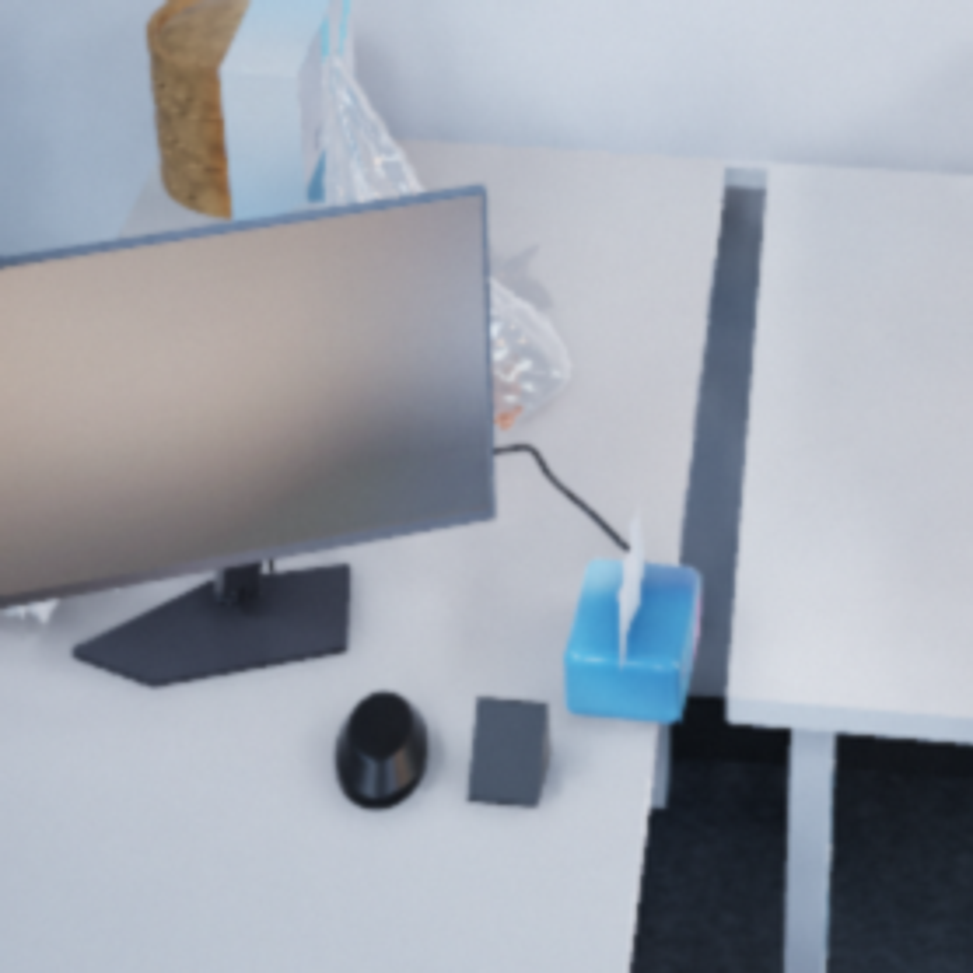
Input: Is the breadth of the dark grey rectangular block smaller than 0.13 feet?
Output: no
Input: How wide is the mouse, for grasping purposes?
Output: 0.3 feet
Input: What is the direct line distance between the tissue pack @ (621, 610) and the monitor @ (180, 358)?
Output: 1.2 feet
